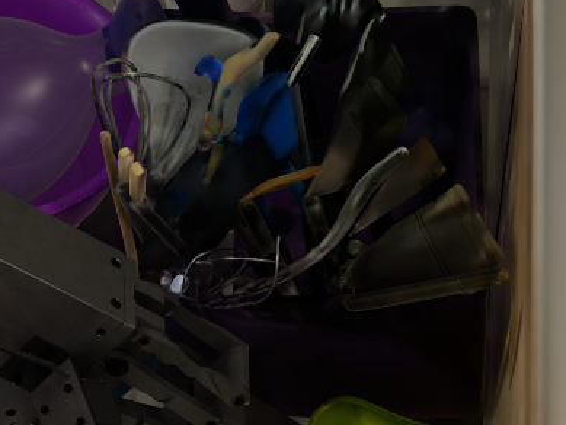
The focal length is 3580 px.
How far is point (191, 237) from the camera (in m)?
1.559
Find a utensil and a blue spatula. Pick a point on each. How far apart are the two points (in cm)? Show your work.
Utensil: pixel (368, 130), depth ~ 157.0 cm
Blue spatula: pixel (283, 136), depth ~ 156.0 cm
Offset in the image plane ~ 3.7 cm
Depth offset = 157.0 - 156.0 = 1.0 cm
Straight-line distance = sqrt(offset in the image plane**2 + depth offset**2) = sqrt(3.7**2 + 1.0**2) = 3.8 cm
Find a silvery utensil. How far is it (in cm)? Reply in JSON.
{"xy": [367, 184], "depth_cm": 152.8}
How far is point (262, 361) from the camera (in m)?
1.610
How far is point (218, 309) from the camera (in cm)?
158.1
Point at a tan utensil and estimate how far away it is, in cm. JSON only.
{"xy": [261, 50], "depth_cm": 155.5}
